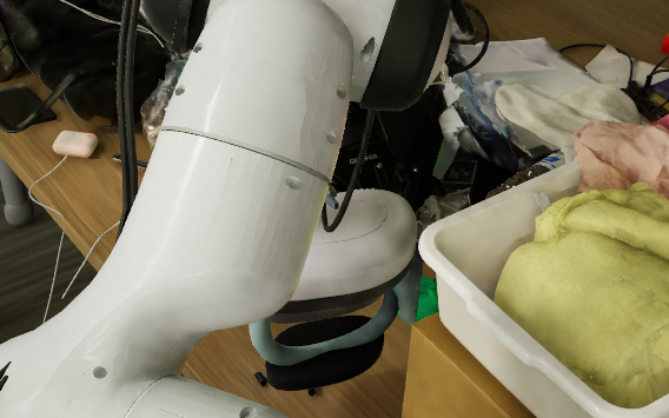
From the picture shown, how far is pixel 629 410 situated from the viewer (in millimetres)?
816

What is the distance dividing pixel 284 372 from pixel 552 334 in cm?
34.1

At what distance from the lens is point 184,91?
0.675 meters

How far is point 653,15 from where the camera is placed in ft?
6.579

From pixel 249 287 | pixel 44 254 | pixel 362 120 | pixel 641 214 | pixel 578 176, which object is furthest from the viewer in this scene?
pixel 44 254

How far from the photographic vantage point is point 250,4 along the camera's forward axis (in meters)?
0.654

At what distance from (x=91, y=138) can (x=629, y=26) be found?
3.180 ft

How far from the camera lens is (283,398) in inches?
51.02

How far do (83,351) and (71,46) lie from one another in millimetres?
1223

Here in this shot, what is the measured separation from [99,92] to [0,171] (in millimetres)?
922

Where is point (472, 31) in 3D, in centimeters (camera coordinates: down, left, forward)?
(-12.7, -9.9, 79.1)

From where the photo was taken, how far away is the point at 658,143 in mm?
1055

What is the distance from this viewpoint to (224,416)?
62.5 centimetres

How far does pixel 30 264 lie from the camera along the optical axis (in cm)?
251.8

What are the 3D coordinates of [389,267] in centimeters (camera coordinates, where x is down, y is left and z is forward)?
(5.7, -5.3, 107.8)

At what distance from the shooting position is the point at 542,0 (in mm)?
2048

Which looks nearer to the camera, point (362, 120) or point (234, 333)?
point (362, 120)

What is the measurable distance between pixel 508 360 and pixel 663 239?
17.4cm

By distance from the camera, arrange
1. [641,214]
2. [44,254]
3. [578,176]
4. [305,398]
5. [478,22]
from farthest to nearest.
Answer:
[44,254]
[478,22]
[305,398]
[578,176]
[641,214]

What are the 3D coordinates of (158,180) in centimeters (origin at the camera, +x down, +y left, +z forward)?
(-1.6, 10.3, 64.5)

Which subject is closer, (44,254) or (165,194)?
(165,194)

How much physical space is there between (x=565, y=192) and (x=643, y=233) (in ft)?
0.367

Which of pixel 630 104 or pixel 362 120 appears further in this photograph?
pixel 630 104
